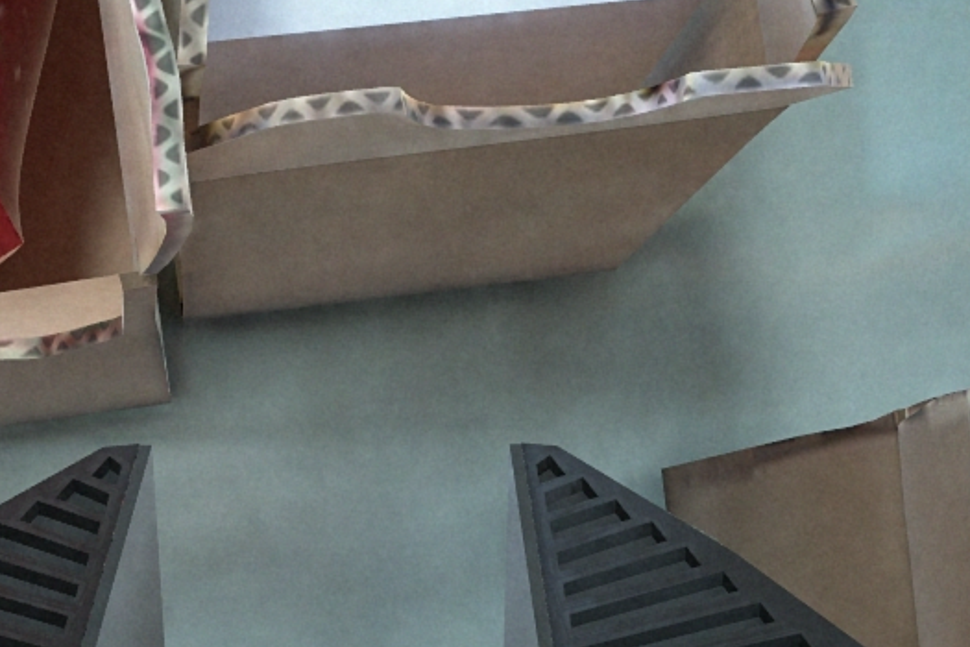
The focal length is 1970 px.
Lining the jaws up with the surface at (769,10) requires a translation of 2.7 in to the right and 0.4 in up.
The left-right offset of the surface at (597,300) with respect to the end effector is 2.2 in to the right.
Looking through the camera, the surface at (597,300) is about 19.0 in away.
Along the gripper's pointing direction, the surface at (769,10) lies ahead of the fingertips by 7.0 in.
